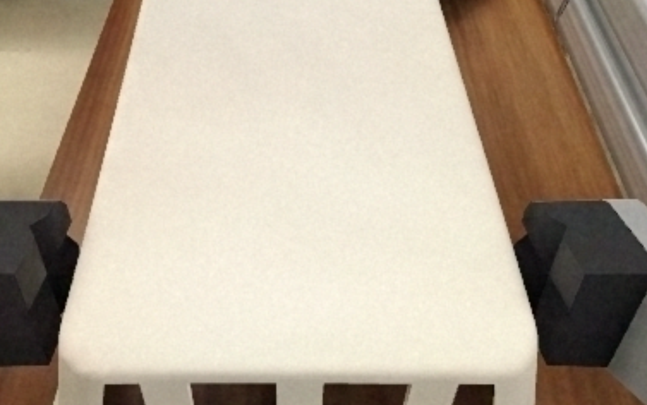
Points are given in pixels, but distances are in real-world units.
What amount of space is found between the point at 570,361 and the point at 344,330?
0.032 meters

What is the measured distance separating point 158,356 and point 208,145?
34 millimetres

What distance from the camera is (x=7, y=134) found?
339 mm

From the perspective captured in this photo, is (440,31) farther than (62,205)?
Yes

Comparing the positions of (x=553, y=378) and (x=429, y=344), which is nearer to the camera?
(x=429, y=344)

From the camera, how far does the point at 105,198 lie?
8.2 centimetres

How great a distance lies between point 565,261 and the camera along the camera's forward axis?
2.95 inches

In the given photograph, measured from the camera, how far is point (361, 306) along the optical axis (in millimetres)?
75

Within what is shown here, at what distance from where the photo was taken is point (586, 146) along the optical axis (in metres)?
0.181

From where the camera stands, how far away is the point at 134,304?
0.238 feet

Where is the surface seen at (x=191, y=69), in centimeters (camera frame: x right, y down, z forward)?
(-2.4, -2.4, 9.8)

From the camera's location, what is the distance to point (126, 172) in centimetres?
8.4

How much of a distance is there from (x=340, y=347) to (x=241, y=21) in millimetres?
66

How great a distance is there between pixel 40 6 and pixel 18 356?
1.378ft

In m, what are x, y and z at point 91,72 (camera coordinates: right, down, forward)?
(-0.082, -0.046, 0.190)

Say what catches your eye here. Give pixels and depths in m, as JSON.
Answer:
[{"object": "white basket", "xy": [309, 268], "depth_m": 0.077}]

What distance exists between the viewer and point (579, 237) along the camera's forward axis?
7.6cm

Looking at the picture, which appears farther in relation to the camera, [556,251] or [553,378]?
[553,378]
